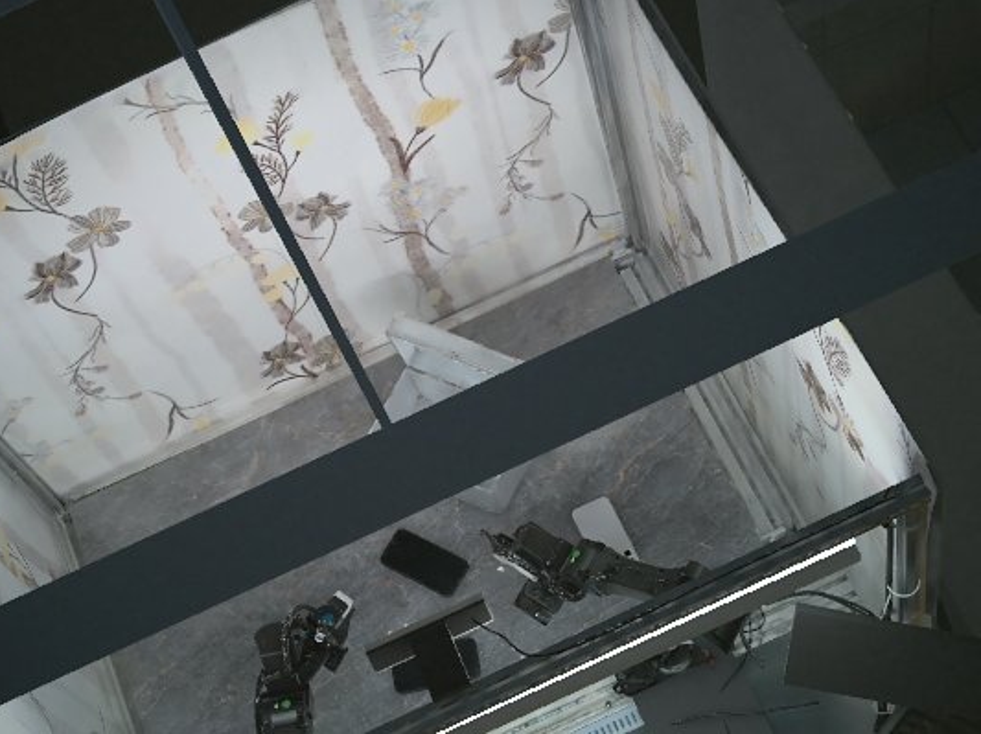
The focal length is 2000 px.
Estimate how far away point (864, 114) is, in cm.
368.1
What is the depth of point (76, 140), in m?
2.96
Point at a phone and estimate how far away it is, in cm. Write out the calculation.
Location: (413, 563)
Edges: (388, 544), (461, 581)
Size in the image = sqrt((461 - 388)^2 + (581 - 544)^2) = 82 px
Actual size: about 14.9 cm
Depth = focal length * actual size / size in the image = 2000 * 14.9 / 82 = 363.4 cm
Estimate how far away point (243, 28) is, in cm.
291.6
